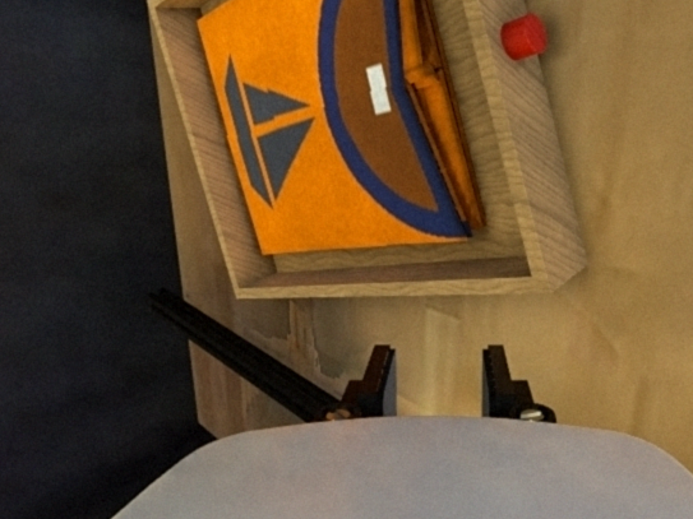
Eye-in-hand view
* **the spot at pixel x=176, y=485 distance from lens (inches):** 4
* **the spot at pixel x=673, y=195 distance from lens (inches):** 9
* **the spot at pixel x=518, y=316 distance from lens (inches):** 13
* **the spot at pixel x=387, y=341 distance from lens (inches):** 16
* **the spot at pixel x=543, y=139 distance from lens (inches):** 10
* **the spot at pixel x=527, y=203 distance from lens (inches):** 10
